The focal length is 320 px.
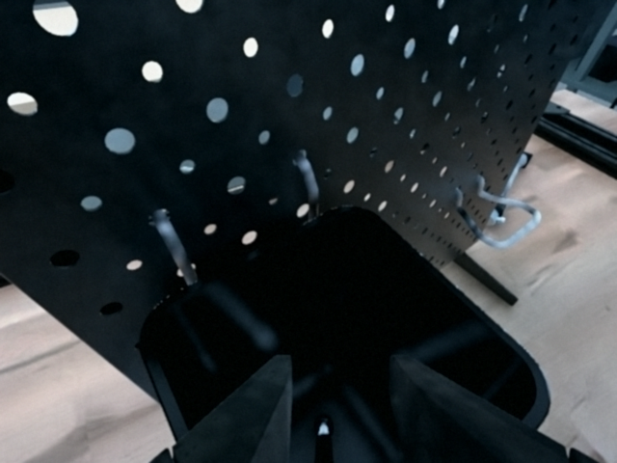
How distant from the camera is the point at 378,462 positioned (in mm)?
179

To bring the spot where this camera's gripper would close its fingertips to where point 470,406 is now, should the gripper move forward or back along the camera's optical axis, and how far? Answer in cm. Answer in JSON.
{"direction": "back", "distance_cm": 2.5}

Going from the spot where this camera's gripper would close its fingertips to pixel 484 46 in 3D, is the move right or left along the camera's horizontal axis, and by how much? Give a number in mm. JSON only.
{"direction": "right", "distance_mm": 72}

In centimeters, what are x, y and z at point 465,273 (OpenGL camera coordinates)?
(16.5, -4.4, -33.4)

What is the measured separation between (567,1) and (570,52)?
0.05 m

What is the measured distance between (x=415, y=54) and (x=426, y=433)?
0.398 feet

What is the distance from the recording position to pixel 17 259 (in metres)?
0.08

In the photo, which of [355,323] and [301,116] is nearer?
[301,116]

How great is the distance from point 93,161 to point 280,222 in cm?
6.7

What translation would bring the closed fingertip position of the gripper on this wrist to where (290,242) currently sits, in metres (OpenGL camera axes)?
(-0.014, 0.029, -0.044)

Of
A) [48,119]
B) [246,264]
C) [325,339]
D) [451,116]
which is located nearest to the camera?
[48,119]

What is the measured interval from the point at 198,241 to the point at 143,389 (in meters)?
0.08

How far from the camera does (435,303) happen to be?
0.365 ft

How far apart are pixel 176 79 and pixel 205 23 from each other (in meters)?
0.01

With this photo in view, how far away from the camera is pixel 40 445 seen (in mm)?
236

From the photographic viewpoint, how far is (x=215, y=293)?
107 millimetres

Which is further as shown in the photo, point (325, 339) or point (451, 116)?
point (325, 339)

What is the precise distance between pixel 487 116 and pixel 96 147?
0.19 meters

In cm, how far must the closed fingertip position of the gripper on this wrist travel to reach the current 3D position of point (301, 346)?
11.7

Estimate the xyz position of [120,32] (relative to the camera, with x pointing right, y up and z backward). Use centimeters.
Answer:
(-3.8, 4.0, -6.4)

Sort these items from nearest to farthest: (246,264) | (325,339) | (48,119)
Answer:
1. (48,119)
2. (246,264)
3. (325,339)

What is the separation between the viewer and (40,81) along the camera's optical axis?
0.06m

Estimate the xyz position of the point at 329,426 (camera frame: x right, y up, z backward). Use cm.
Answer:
(1.2, -11.1, -18.1)

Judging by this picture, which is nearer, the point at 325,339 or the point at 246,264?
the point at 246,264

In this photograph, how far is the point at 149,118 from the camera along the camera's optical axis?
0.252 feet

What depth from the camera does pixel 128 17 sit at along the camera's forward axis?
64 millimetres

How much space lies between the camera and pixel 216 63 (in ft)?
0.26
